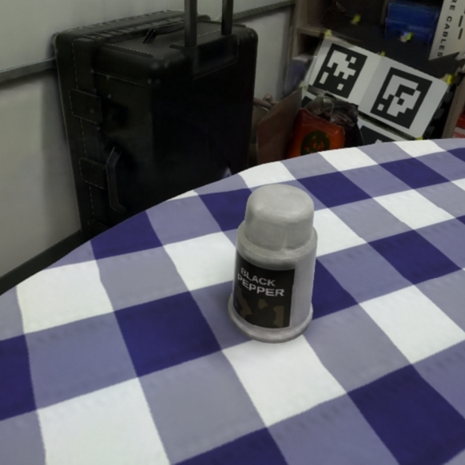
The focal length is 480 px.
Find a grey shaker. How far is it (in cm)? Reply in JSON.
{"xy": [268, 240], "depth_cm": 21.3}
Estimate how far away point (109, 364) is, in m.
0.220
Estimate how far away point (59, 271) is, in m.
0.267
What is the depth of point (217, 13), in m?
1.515
